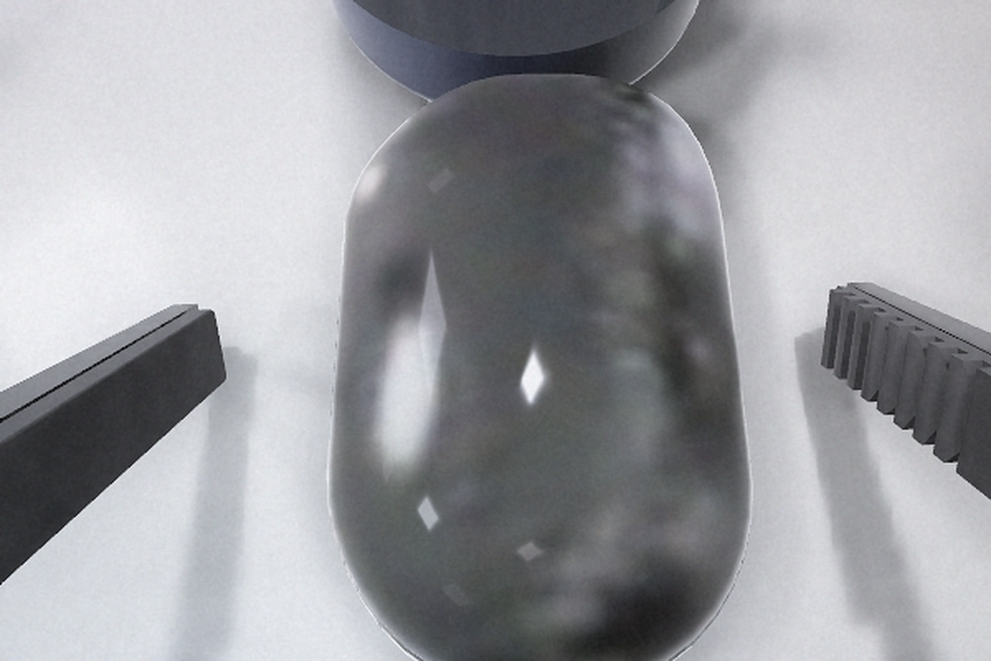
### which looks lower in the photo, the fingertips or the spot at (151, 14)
The fingertips.

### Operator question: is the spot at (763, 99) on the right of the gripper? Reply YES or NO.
YES.

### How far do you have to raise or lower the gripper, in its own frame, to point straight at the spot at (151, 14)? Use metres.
0.051 m up.

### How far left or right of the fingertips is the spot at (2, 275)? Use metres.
0.092 m left.

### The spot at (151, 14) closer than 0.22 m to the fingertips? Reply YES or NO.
YES.

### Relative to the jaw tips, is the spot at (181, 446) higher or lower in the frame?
Lower.

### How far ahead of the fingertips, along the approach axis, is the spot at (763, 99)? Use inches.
Around 1.5 in.

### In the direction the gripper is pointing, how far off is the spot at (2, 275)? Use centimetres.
Around 2.0 cm.

